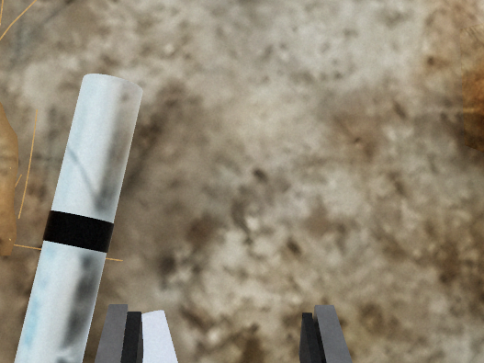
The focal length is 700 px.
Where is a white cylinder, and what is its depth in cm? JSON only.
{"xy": [57, 302], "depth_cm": 19.4}
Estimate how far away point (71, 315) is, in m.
0.20
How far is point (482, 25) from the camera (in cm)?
25.1
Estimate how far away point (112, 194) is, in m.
0.20
